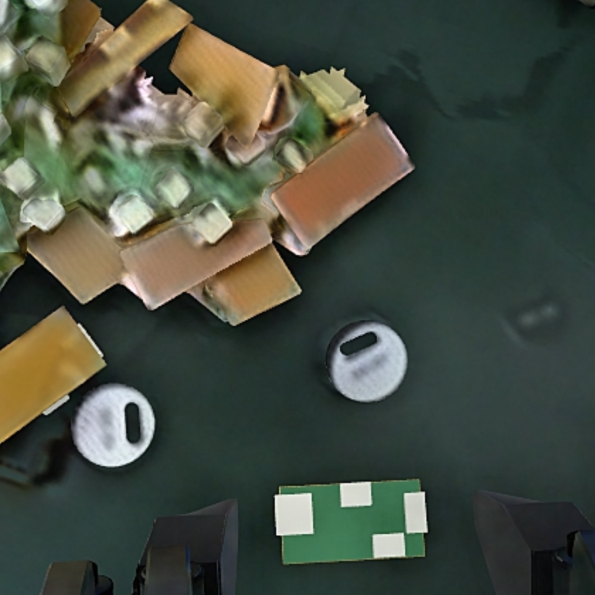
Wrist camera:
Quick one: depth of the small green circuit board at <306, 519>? around 23.2 cm
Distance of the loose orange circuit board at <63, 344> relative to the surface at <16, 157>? around 3.9 cm
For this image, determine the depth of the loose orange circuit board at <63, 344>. around 23.9 cm
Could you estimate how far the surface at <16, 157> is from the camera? around 23.4 cm
